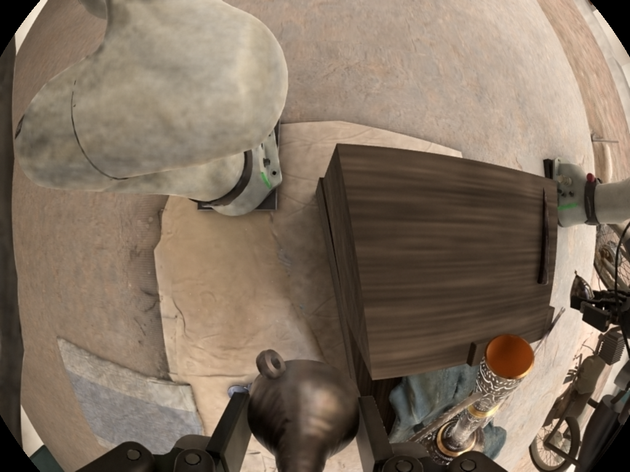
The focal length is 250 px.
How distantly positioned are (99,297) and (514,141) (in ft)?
4.072

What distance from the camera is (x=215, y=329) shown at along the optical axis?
20.01 inches

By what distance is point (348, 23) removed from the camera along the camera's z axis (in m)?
0.485

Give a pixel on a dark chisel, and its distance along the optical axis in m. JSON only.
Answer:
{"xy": [544, 268], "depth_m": 0.185}

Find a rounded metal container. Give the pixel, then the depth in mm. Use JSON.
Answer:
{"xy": [290, 399], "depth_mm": 76}

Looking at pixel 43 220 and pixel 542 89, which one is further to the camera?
pixel 542 89

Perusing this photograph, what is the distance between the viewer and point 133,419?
1.652 feet

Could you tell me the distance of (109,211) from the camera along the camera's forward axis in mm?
487

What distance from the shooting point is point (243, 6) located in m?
0.472

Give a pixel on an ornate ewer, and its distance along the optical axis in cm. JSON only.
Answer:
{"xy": [507, 358], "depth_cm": 16.1}

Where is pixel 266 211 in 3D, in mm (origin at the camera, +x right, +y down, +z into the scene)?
(-98, -49, 501)

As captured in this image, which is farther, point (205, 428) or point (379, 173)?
point (205, 428)

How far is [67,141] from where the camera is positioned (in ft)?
0.304

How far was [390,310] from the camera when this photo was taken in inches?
7.32

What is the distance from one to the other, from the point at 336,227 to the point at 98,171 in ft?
0.782

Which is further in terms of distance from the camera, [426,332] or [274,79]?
[426,332]

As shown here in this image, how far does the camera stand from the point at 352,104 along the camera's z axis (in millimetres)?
497

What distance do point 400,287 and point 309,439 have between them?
0.143 m

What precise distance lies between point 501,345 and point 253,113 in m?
0.257

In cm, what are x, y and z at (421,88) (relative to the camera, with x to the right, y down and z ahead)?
(26.2, -36.1, 50.0)
